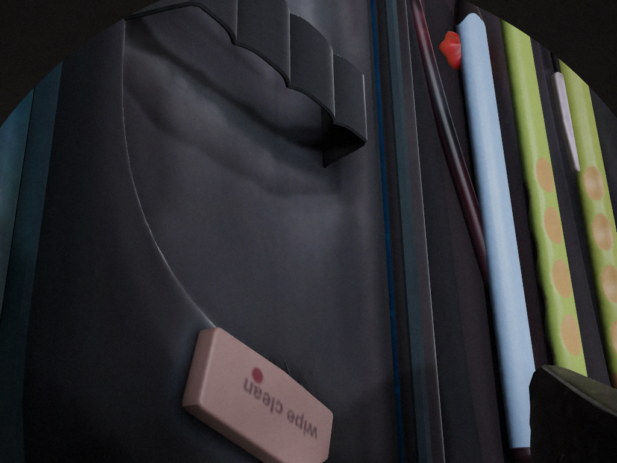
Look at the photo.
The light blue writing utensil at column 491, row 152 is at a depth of 0.17 m.
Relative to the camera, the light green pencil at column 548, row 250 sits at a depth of 0.17 m.
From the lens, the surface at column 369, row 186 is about 0.16 m away.
